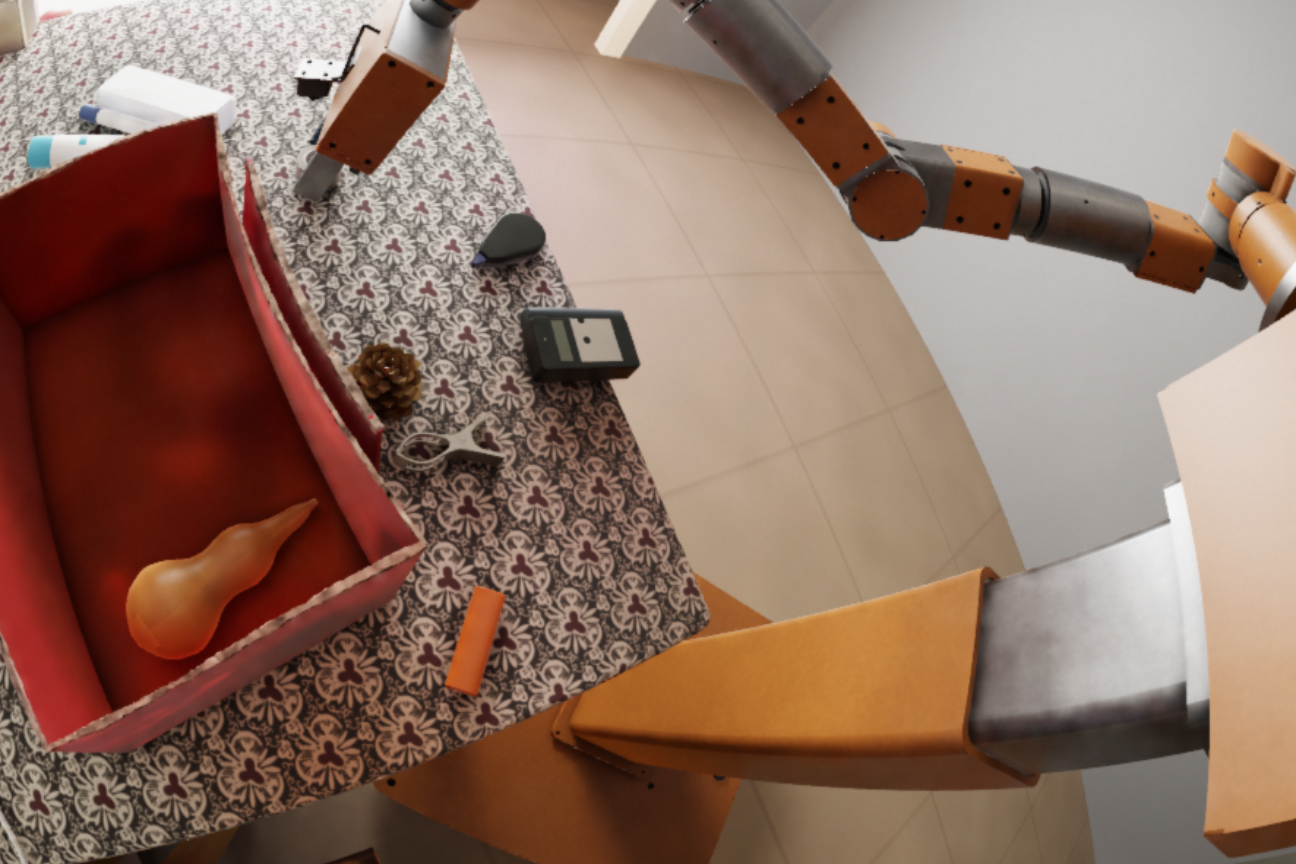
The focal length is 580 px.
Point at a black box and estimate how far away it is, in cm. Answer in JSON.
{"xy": [594, 347], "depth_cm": 43.5}
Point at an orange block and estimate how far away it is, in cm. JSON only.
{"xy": [464, 677], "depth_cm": 30.8}
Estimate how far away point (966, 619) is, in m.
0.333
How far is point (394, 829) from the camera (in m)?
0.811
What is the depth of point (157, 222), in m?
0.279
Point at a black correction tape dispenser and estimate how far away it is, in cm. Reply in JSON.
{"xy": [527, 234], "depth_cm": 46.2}
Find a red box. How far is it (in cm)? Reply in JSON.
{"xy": [185, 366], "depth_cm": 30.4}
